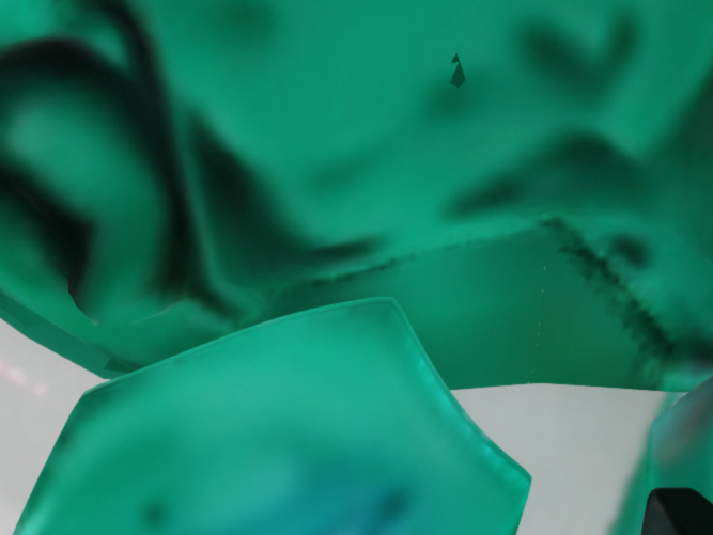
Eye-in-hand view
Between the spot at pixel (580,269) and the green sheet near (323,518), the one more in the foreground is the green sheet near (323,518).
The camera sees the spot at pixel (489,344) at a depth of 147 mm.
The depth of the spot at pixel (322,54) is 126 mm.
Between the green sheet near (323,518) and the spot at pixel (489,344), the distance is 38 mm.
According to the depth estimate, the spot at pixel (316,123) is 127 mm from the camera.
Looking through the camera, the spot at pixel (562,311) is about 147 mm away.
